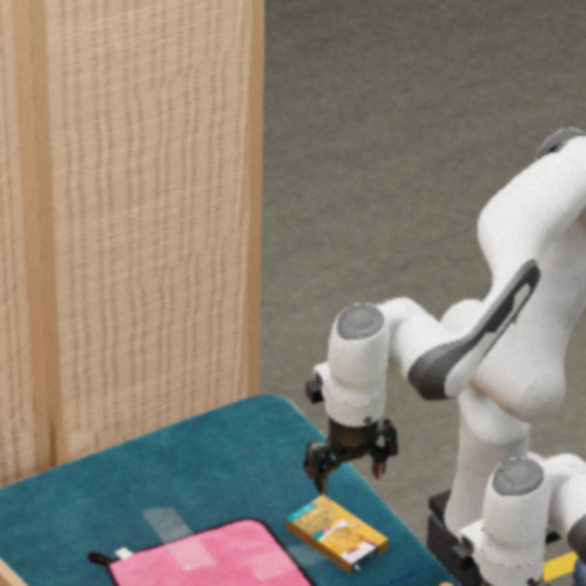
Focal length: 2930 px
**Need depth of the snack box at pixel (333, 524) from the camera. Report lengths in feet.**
15.6 feet

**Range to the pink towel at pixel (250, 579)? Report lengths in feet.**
15.4 feet

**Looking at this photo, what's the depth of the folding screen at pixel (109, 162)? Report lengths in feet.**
15.6 feet

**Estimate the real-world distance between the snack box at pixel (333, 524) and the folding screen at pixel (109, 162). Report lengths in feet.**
2.3 feet

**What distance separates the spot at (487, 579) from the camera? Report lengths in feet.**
13.2 feet

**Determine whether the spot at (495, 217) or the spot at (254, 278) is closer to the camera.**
The spot at (495, 217)

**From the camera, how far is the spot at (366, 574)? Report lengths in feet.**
15.5 feet

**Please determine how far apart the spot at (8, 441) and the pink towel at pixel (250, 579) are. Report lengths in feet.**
1.7 feet

